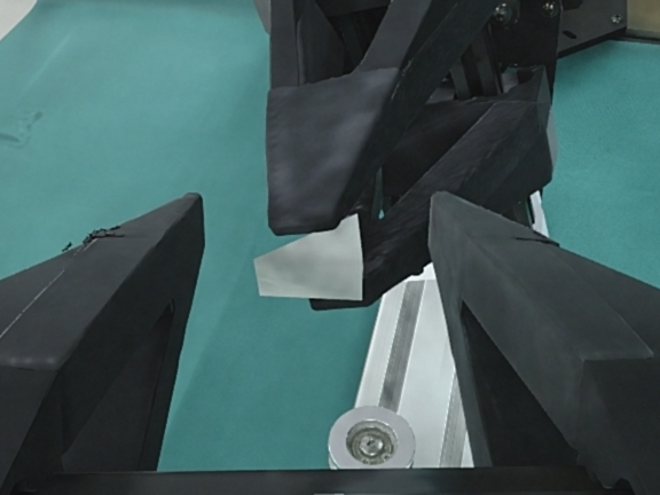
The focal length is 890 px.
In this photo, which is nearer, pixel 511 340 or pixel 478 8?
pixel 511 340

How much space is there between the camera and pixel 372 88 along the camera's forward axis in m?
0.166

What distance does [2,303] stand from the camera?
0.335 ft

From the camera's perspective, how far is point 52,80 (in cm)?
61.2

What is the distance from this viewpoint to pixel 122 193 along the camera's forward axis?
529 millimetres

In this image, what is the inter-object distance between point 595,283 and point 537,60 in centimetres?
14.7

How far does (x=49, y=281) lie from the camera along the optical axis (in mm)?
110

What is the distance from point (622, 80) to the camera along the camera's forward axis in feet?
1.973

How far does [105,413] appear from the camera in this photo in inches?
5.07

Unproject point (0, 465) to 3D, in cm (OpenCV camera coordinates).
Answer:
(-2.8, 1.9, 7.6)

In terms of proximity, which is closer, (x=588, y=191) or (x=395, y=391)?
(x=395, y=391)

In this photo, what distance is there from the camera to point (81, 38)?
650mm

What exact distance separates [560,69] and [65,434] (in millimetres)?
571

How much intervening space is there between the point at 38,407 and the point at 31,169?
1.620 feet

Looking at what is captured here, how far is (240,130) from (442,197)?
43.2 cm

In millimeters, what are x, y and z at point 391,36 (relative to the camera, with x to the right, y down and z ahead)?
(12, -41, 171)

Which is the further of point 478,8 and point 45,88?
point 45,88
